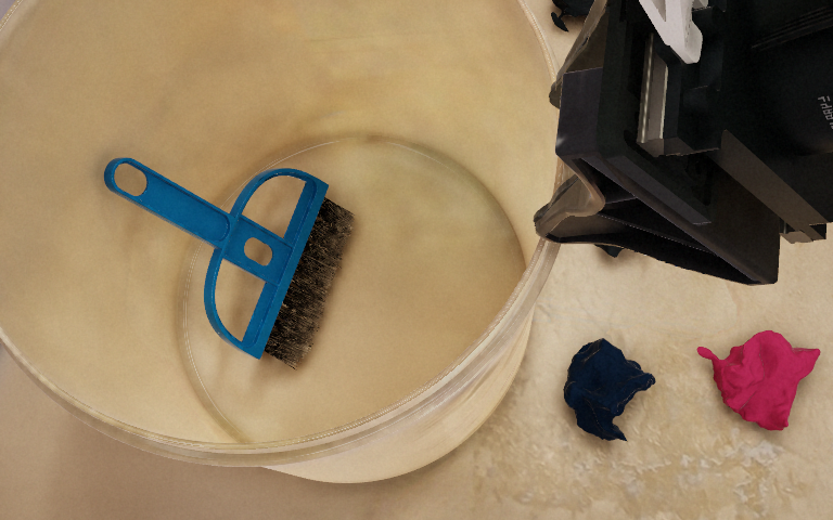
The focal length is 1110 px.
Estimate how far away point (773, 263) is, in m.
0.317
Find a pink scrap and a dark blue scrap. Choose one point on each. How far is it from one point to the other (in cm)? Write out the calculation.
Pink scrap: at (768, 374), depth ≈ 59.6 cm
Dark blue scrap: at (619, 378), depth ≈ 59.1 cm
Difference in the image plane ≈ 8.1 cm
Depth difference = 59.6 - 59.1 = 0.5 cm
Total distance = sqrt(difference in the image plane^2 + depth difference^2) = sqrt(8.1^2 + 0.5^2) = 8.1 cm
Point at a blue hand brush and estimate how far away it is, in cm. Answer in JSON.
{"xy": [195, 210], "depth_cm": 56.7}
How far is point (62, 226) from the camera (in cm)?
50.5
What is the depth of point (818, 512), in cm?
58.7
